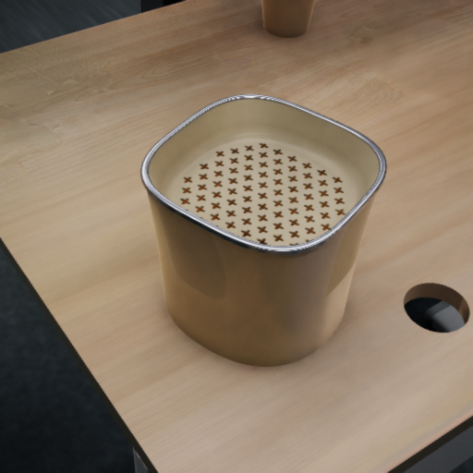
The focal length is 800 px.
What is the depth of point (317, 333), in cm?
56.4
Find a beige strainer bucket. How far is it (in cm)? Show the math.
Position in the image: (283, 321)
Edge pixels: (161, 278), (351, 280)
Apparent span = √((351 - 161)² + (280 - 278)²) = 190 px
Real span ≈ 13.2 cm
Distance from the camera = focal length · real span / apparent span = 800 · 13.2 / 190 = 55.6 cm
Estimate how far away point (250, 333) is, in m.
0.54
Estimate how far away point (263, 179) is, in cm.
56.0
